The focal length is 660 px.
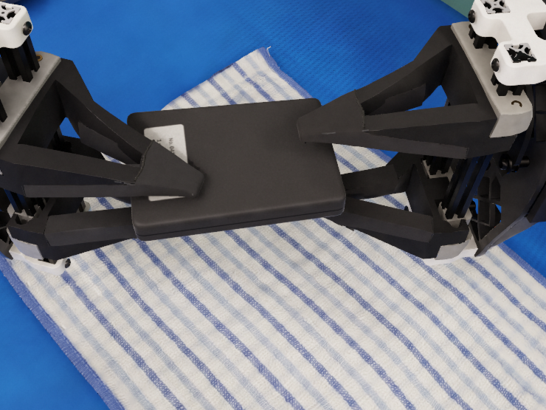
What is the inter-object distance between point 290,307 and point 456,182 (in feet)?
0.515

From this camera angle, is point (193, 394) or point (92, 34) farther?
point (92, 34)

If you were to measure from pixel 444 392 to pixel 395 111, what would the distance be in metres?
0.199

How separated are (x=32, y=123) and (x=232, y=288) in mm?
204

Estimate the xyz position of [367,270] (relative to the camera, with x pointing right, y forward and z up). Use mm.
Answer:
(66, 457, -45)

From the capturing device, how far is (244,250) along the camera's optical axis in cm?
46.2

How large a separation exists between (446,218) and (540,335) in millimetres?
149

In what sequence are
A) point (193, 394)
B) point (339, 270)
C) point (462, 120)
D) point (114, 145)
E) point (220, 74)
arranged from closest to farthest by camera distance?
point (462, 120)
point (114, 145)
point (193, 394)
point (339, 270)
point (220, 74)

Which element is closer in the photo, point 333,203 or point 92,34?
point 333,203

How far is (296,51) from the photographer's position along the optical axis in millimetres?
587

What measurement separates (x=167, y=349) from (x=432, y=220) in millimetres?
189

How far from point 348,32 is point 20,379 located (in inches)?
15.85

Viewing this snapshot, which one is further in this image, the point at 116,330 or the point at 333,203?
the point at 116,330

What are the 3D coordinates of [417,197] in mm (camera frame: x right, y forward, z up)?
(79, 360, 4)

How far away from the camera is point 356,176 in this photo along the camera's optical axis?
348 millimetres

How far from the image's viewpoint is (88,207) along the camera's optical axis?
37.6 cm

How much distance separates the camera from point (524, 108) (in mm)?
267

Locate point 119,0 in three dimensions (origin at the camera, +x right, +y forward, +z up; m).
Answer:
(-0.144, 0.614, 0.191)

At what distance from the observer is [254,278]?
45.0cm

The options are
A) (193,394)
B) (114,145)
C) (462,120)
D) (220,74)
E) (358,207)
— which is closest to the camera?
(462,120)

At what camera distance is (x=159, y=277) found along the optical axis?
17.57 inches

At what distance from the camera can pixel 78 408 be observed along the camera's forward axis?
39.5 cm

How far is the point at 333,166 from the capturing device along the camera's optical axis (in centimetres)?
30.7
